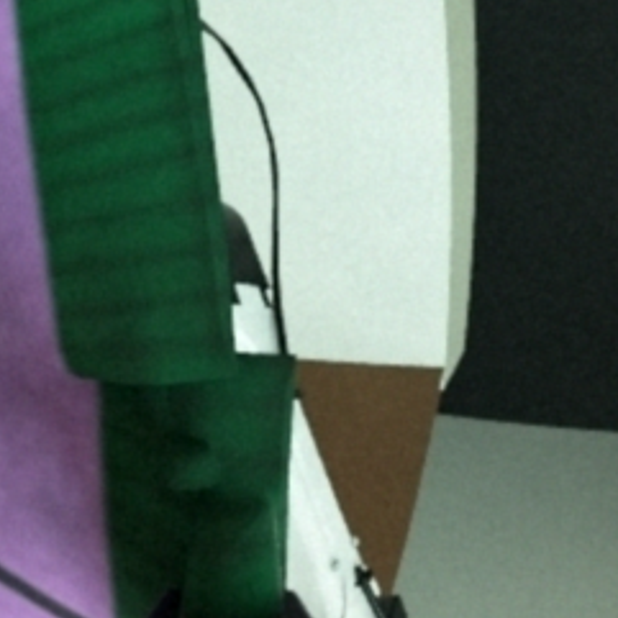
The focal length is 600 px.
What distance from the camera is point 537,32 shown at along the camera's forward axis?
1.18 metres

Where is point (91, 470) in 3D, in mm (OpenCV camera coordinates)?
(-36, 29, 97)

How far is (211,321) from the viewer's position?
0.08 metres

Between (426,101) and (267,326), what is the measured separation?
475mm

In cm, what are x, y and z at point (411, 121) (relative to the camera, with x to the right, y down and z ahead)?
(12.6, -22.1, 69.0)

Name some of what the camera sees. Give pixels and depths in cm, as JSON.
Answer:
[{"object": "purple cloth", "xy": [39, 321], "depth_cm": 9.7}]

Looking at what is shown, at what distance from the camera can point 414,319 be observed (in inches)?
39.69

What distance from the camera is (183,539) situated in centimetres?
8.2

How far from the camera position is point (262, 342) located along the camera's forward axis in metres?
0.27

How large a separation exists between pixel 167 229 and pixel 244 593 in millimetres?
52

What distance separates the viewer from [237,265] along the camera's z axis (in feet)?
0.92

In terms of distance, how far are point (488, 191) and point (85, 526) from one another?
1620mm

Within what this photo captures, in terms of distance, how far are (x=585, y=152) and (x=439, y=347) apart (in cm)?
73.9

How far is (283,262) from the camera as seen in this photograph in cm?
98.1

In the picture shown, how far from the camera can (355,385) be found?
1137 millimetres
